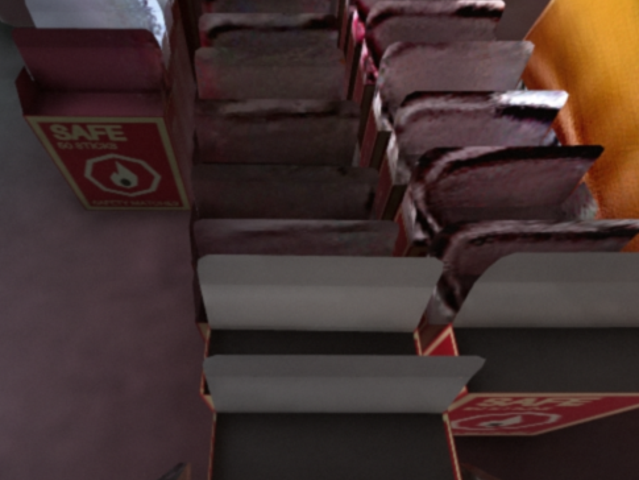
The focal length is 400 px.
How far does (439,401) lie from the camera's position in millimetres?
99

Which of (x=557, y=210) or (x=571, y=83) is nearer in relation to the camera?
(x=557, y=210)

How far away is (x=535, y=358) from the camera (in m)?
0.116

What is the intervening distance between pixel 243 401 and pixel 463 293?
0.263 ft

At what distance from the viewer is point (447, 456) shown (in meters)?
0.100

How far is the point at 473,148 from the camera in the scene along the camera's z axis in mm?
134

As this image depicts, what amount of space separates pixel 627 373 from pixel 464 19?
155 millimetres

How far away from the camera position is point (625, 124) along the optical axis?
0.623 ft

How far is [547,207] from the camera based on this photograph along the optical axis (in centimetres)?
16.0

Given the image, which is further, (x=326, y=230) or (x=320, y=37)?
(x=320, y=37)

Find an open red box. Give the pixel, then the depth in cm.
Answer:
[353, 421], 10.2 cm

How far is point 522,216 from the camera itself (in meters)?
0.157

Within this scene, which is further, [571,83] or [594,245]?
[571,83]

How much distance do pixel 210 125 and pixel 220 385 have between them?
9.7 cm

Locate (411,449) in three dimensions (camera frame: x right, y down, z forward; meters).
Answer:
(0.022, 0.051, 0.100)

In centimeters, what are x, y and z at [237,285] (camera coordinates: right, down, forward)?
(-2.0, 1.1, 9.7)

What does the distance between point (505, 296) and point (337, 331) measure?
4.4 centimetres

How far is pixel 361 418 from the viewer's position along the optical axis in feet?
0.336
